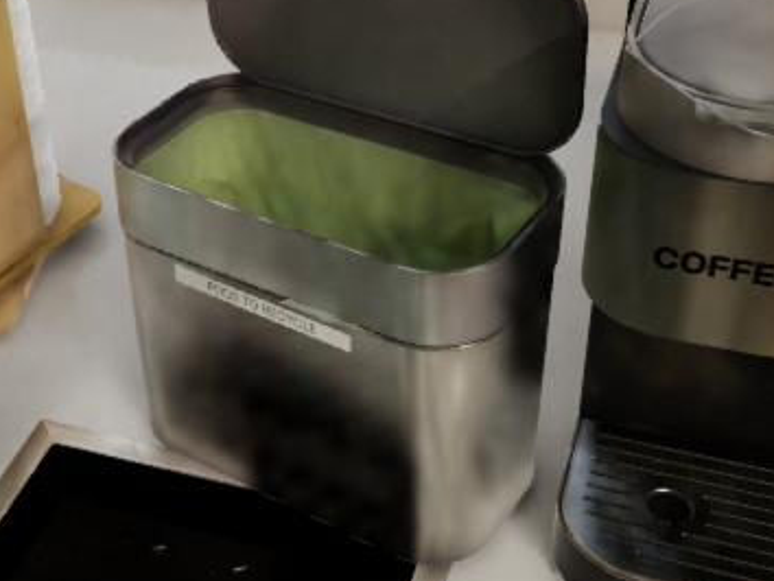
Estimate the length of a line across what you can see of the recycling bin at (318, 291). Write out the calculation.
True size: about 24.6 cm
Edges: (116, 196), (559, 257)
Size in the image = sqrt((559 - 116)^2 + (257 - 196)^2) = 447 px
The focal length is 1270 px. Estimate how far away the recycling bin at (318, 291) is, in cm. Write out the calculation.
Depth = focal length * true size / size in the image = 1270 * 24.6 / 447 = 69.9 cm
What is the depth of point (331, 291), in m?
0.660
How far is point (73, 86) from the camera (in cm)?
126.9
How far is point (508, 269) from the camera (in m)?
0.629
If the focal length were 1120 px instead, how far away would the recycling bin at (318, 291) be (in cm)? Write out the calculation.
Depth = focal length * true size / size in the image = 1120 * 24.6 / 447 = 61.6 cm
